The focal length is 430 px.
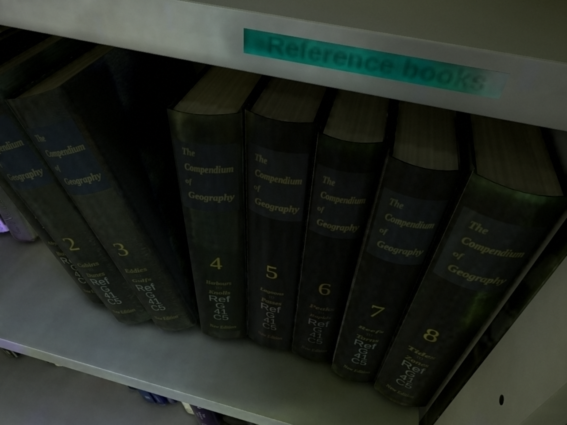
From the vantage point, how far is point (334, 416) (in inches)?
16.87

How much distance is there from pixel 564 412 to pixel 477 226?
0.364 feet

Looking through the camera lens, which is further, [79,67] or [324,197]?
[79,67]

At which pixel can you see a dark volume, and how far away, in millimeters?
(324, 291), 384 millimeters

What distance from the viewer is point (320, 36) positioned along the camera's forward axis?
0.548ft

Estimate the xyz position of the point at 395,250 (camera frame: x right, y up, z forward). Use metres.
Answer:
(0.083, -0.028, 0.315)

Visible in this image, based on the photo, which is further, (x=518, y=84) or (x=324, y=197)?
(x=324, y=197)

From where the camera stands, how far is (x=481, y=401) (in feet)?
1.012

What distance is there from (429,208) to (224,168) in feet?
0.492

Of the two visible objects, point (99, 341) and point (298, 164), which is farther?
point (99, 341)

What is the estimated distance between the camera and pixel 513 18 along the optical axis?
0.183 meters

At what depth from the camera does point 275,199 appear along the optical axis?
33.2cm

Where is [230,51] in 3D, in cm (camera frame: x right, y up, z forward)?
(-2.2, 6.9, 18.1)

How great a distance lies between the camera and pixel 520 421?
249mm

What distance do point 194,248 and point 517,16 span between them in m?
0.296

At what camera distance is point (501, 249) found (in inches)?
10.82

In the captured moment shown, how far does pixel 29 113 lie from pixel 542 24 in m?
0.329

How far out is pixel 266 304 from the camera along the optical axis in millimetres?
424
